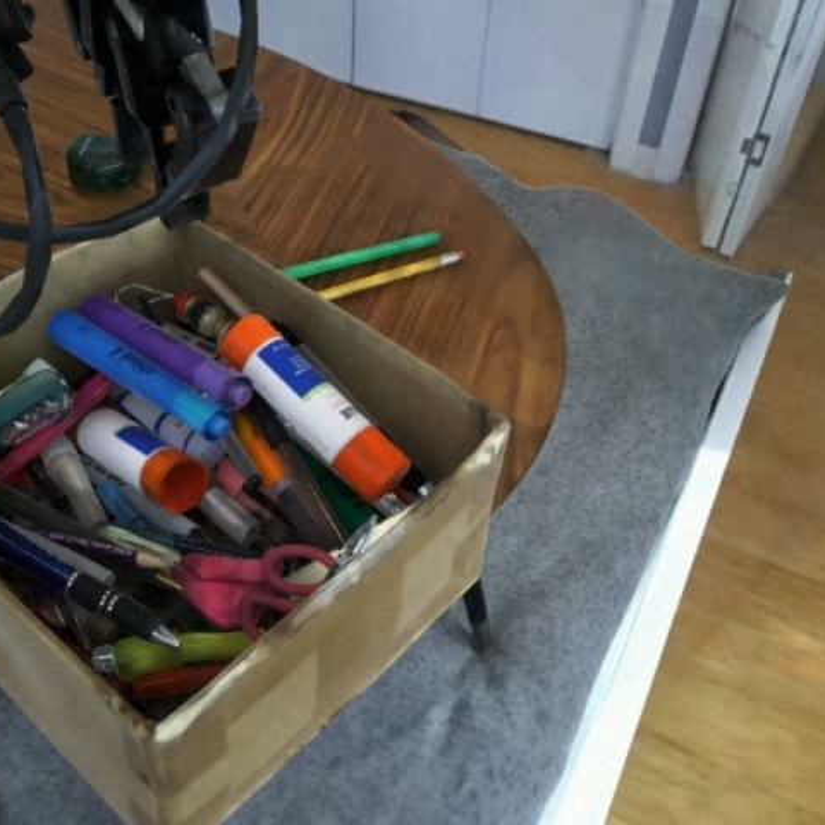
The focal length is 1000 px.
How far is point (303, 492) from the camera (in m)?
0.457
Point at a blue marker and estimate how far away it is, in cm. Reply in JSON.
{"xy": [103, 353], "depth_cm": 48.4}
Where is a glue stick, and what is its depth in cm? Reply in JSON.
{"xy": [281, 365], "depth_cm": 45.7}
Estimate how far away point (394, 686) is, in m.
0.999
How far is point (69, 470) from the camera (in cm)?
47.8
